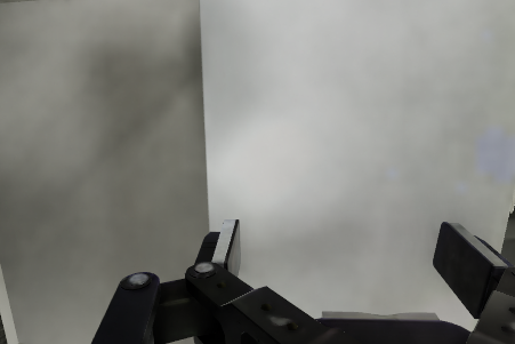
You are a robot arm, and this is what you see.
**Am I to the right of the spot at (142, 232), meaning I should slide left? Write 1 for yes and 0 for no.**
1

**In the gripper's frame of reference, is the spot at (508, 204) up or down from the jaws' axis, and how much?**
Estimate: 9 mm up.

**how far left-right is the spot at (508, 204) relative to the hand**
It comes to 86 mm to the right.

